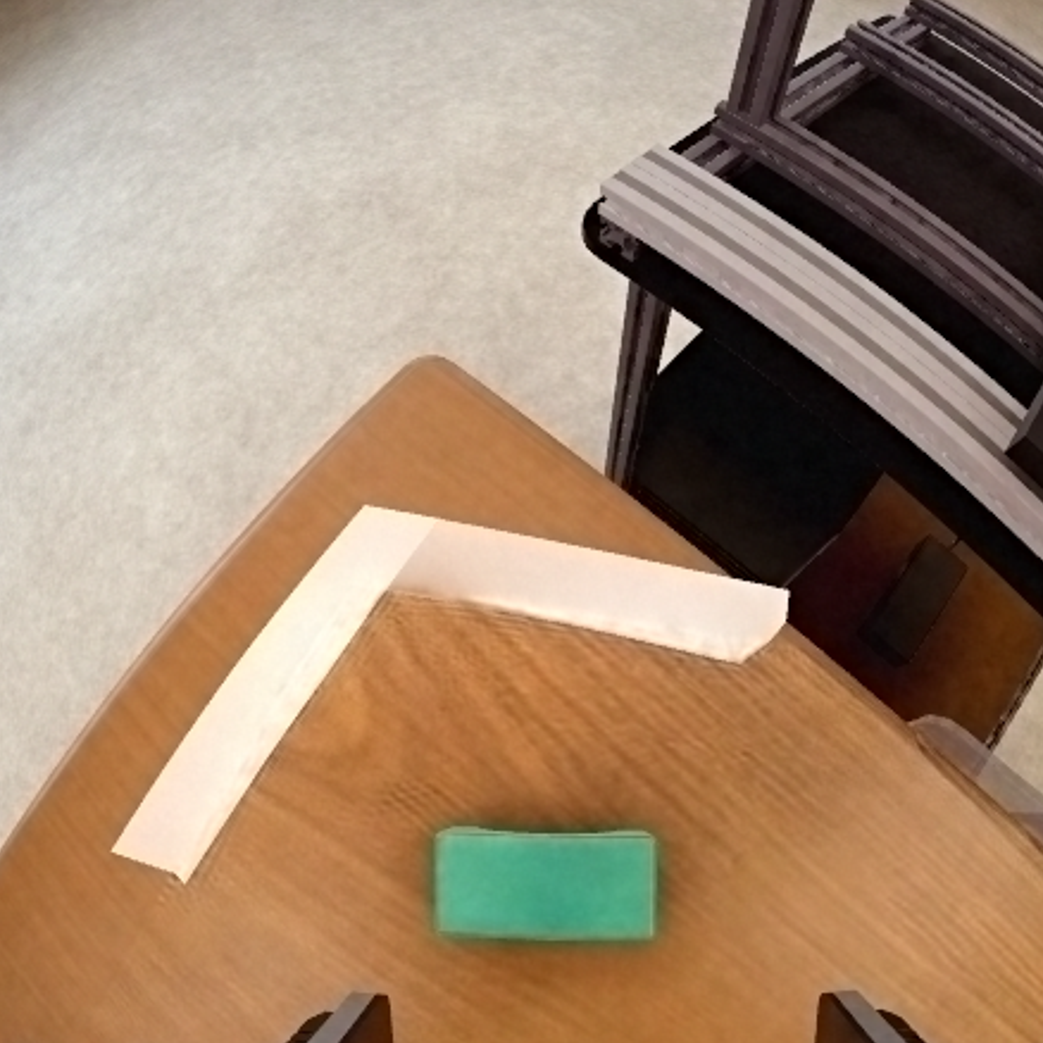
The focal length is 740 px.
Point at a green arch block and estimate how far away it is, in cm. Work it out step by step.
Position in the image: (615, 896)
Edges: (436, 881), (656, 887)
Size in pixels = √((656 - 436)² + (887 - 881)²) = 220 px
True size ≈ 5.9 cm
Distance from the camera = focal length · true size / size in pixels = 740 · 5.9 / 220 = 19.8 cm
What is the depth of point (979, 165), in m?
0.336
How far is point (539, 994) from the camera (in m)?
0.209
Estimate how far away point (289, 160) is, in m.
1.085
